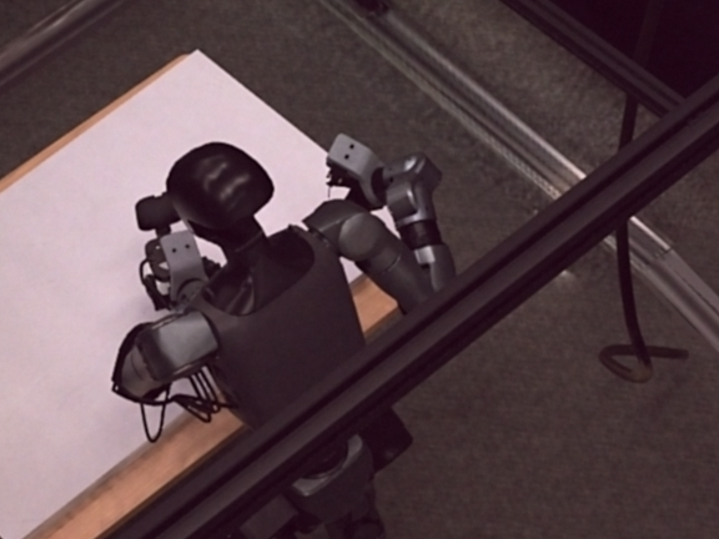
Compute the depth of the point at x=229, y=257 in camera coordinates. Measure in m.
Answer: 3.55 metres
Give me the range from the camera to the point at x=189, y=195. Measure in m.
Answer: 3.47 metres
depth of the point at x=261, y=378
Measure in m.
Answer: 3.60 metres
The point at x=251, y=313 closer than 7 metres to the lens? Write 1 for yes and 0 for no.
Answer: 1
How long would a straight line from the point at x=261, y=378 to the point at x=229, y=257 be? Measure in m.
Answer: 0.17 metres
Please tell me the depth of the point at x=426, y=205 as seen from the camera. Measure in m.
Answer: 3.80 metres
